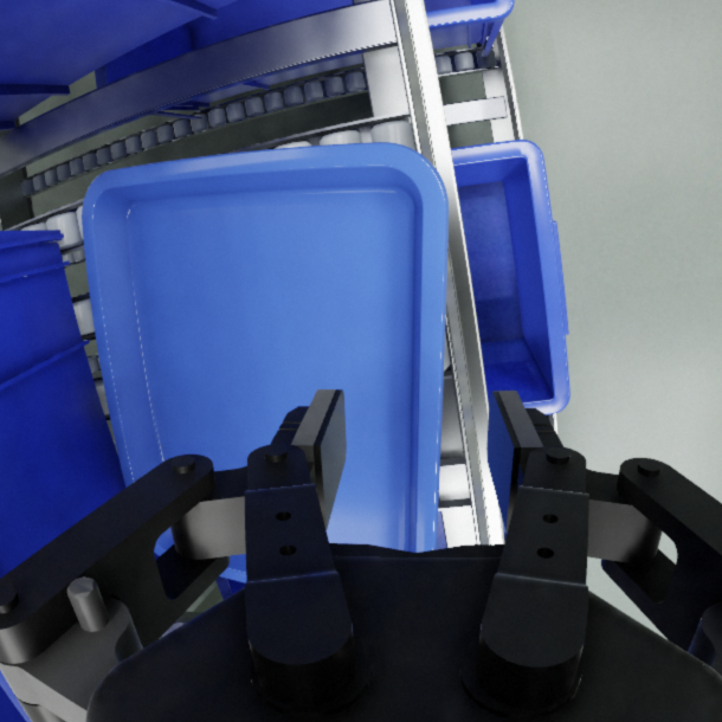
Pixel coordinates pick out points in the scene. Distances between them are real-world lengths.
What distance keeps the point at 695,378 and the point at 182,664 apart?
1.11 meters

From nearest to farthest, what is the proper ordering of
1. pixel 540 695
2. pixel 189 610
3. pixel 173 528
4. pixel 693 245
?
pixel 540 695 → pixel 173 528 → pixel 693 245 → pixel 189 610

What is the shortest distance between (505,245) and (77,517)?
2.257 ft

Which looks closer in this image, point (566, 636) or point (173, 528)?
point (566, 636)

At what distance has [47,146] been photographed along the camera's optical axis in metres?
0.39

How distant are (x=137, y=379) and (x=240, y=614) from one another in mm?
376

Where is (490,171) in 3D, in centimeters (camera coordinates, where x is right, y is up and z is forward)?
(15.8, 23.8, 67.7)

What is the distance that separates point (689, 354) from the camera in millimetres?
951

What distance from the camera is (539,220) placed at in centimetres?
59.6

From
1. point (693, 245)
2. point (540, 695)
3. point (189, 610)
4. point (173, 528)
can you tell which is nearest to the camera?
point (540, 695)

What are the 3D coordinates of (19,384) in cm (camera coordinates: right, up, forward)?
(-23.3, -1.4, 34.4)

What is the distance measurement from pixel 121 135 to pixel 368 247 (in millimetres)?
1226

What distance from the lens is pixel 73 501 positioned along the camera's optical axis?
1.247 ft

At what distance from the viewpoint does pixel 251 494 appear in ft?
0.30

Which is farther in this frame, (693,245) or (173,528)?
(693,245)

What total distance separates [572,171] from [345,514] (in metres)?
0.81

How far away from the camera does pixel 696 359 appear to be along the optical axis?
948 millimetres

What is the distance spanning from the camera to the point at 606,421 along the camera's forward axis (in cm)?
105.2

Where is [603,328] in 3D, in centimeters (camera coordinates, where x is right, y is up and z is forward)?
(44.9, 6.3, 100.2)

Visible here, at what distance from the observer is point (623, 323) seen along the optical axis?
98.5 cm

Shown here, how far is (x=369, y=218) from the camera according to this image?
31.6cm

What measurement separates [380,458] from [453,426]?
0.07 metres
